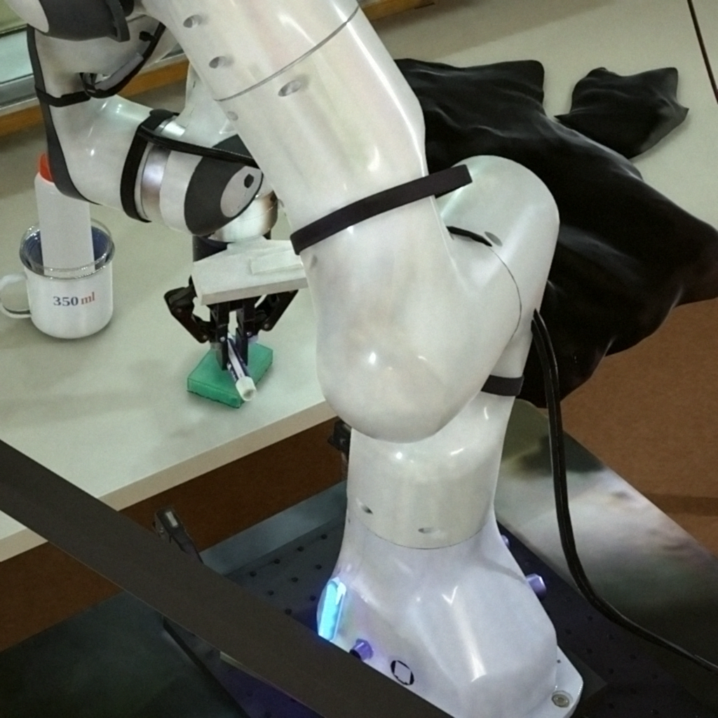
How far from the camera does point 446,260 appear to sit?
3.426ft

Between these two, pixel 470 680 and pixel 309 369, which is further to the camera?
pixel 309 369

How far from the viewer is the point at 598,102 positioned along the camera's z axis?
2.153 meters

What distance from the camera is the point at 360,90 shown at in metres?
1.028

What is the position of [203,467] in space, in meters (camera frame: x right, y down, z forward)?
(-0.155, 0.108, 1.668)

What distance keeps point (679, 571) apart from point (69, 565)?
4.291 ft

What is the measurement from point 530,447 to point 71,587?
1.141 meters

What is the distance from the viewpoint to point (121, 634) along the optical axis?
137.9 cm

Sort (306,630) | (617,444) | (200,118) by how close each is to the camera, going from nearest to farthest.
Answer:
1. (306,630)
2. (200,118)
3. (617,444)

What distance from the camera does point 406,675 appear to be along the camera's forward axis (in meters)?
1.255

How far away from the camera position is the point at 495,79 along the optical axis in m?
2.187

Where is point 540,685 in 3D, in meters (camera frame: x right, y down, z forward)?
(0.137, 0.246, 1.258)

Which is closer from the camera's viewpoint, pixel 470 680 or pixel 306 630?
pixel 306 630

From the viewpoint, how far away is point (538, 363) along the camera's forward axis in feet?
5.952

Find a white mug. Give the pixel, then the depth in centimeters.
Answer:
(52,303), 173.9 centimeters

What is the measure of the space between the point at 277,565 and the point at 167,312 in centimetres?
47.0

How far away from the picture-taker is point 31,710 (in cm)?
131.5

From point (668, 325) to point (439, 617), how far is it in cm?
193.1
